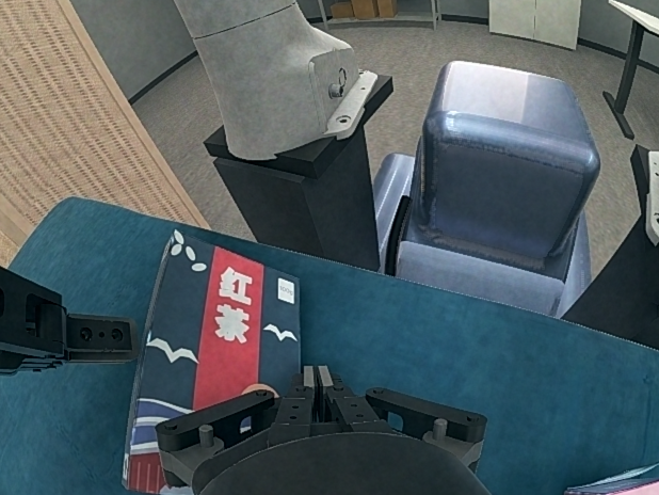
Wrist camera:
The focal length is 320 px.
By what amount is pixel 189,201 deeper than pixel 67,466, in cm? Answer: About 94.0 cm
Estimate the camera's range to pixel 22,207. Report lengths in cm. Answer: About 55.2 cm
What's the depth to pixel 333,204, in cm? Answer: About 39.1 cm
